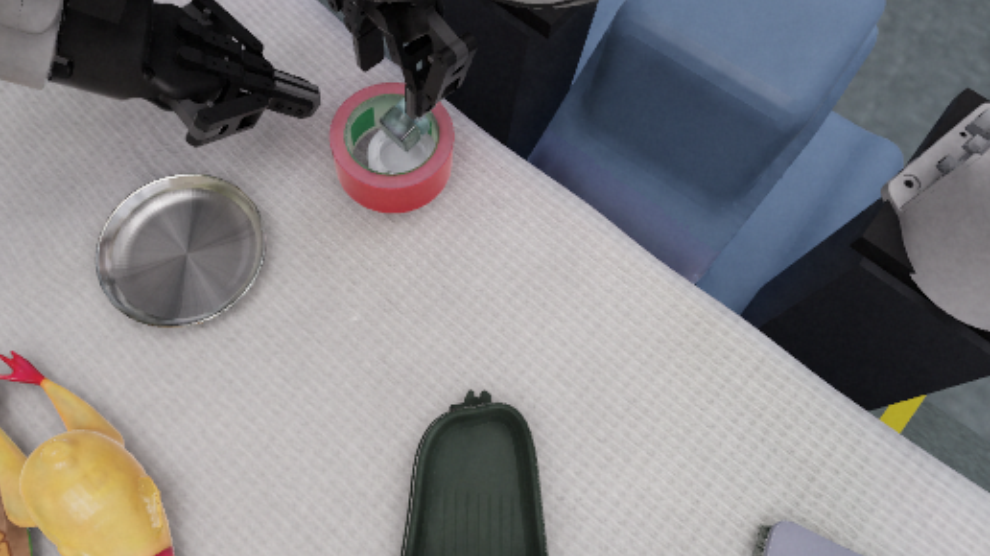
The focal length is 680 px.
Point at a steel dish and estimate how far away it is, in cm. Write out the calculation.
Position in the image: (192, 244)
Edges: (96, 250), (266, 250)
Apparent size = 266 - 96 = 170 px
Physical size ≈ 13.7 cm
Distance from the camera = focal length × physical size / apparent size = 680 × 13.7 / 170 = 54.8 cm
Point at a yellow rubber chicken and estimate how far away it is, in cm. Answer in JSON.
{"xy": [123, 510], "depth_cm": 44.5}
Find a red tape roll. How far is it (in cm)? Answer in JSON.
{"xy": [344, 140], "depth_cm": 55.8}
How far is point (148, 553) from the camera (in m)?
0.448
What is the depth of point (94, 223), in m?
0.576
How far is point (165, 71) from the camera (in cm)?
43.3
